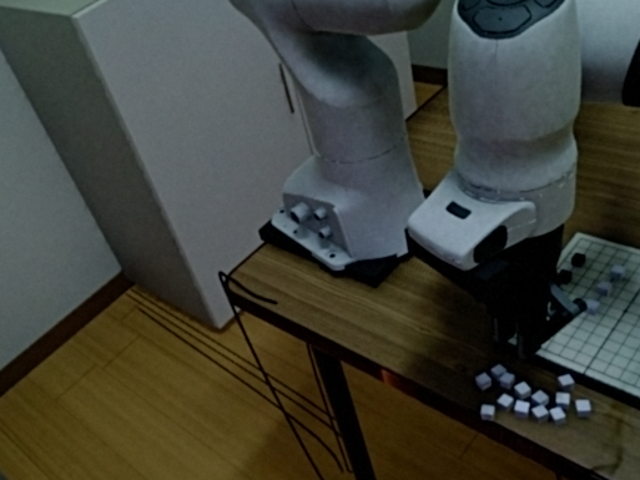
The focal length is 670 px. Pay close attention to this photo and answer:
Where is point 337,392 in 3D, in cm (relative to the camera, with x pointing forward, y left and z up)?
(102.9, -2.5, -23.4)

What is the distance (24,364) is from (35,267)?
0.299 m

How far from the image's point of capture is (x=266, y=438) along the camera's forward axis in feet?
5.229

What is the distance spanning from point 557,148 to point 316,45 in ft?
1.064

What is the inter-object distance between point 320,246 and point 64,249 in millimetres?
1289

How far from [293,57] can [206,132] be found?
925 mm

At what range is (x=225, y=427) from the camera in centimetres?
164.3

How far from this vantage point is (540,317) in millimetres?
624

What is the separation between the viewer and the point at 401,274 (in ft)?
2.753

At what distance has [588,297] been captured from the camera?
28.80 inches

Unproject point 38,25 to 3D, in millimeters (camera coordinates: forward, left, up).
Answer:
(1402, 598, 452)

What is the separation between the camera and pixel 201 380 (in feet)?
5.822

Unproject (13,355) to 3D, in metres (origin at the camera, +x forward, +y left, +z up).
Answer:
(1.890, 0.896, -0.338)

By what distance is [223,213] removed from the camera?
1.730 m

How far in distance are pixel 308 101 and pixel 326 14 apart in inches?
4.49

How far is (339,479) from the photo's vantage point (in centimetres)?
147.3

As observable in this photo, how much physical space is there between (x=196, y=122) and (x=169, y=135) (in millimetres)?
83

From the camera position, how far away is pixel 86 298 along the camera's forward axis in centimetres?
203.2
